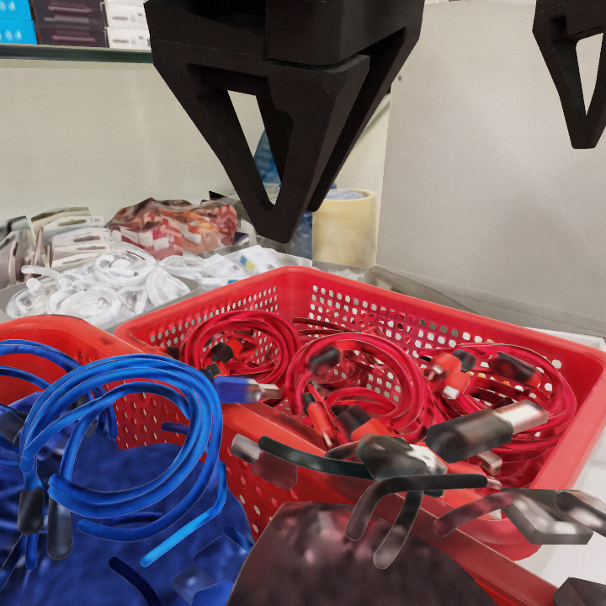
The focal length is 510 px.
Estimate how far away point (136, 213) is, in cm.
62.0
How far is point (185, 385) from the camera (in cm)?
16.4
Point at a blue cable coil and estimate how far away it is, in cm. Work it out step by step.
Location: (59, 527)
Opposite edges: (47, 538), (186, 363)
Size in pixels = √((186 - 47)² + (538 - 363)²) = 223 px
True size ≈ 6.3 cm
Distance from the camera = focal length × true size / size in pixels = 510 × 6.3 / 223 = 14.4 cm
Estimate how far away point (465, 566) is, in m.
0.124
